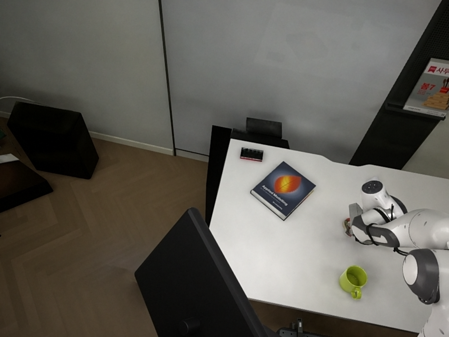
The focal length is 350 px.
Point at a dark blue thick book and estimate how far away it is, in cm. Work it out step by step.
Pixel: (290, 185)
Edge pixels: (268, 174), (299, 205)
Apparent span = sqrt((299 - 268)**2 + (205 - 174)**2) = 44 px
Physical span ~ 20.7 cm
Depth = focal length * physical span / apparent span = 350 * 20.7 / 44 = 164.7 cm
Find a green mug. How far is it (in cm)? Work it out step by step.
Pixel: (351, 280)
Edge pixels: (346, 292), (364, 270)
Apparent span = sqrt((364 - 346)**2 + (292 - 270)**2) = 28 px
Physical span ~ 11.9 cm
Depth = focal length * physical span / apparent span = 350 * 11.9 / 28 = 148.8 cm
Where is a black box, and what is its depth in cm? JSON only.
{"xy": [52, 150], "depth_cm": 229.9}
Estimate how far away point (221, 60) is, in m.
1.904
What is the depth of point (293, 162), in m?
1.810
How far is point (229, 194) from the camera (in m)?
1.685
